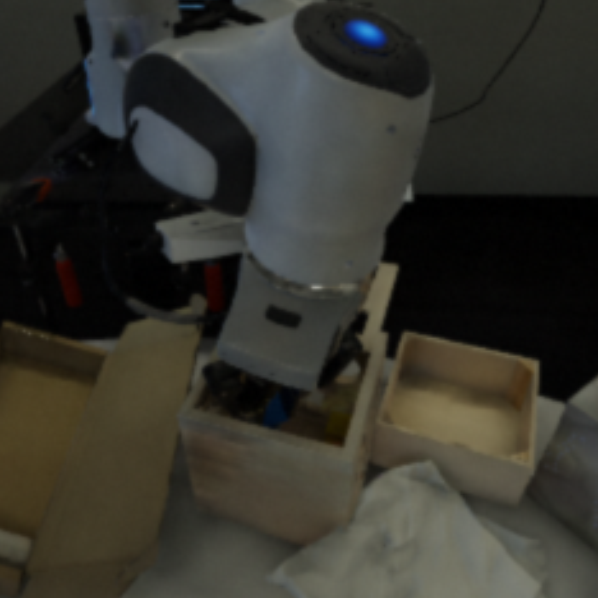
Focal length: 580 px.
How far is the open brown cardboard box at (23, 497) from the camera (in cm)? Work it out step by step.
Physical size ≈ 27.0 cm
Edge pixels: (4, 594), (57, 334)
Apparent size = √((57 - 4)² + (594 - 334)²) = 265 px
Depth = focal length × physical size / apparent size = 580 × 27.0 / 265 = 59.1 cm
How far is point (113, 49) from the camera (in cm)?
68.3
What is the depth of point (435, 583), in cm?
45.7
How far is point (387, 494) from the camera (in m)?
0.496
